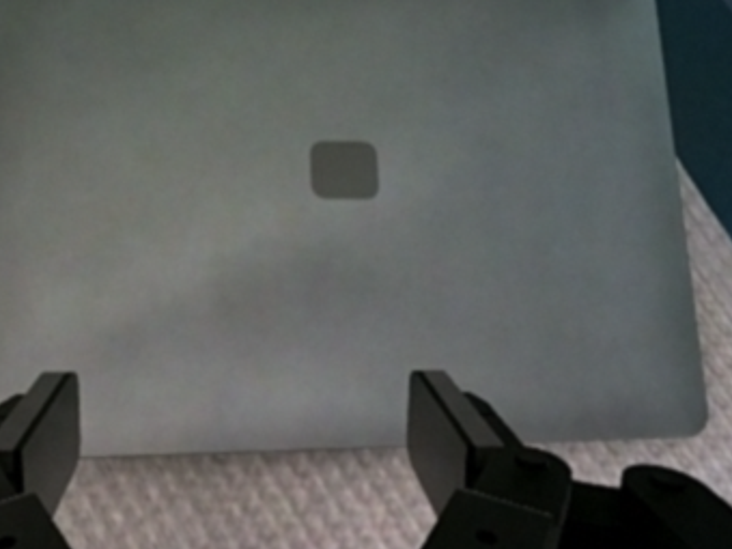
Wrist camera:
range to the gray laptop at (242, 229) ... 26.3 cm.
closest between point (580, 289) and point (169, 539) ... Point (169, 539).
lens-to-point (130, 453) distance ... 24.5 cm.
point (466, 420) depth value ... 12.9 cm.
est. distance point (130, 453) to the gray laptop at (242, 229) ... 9.5 cm.
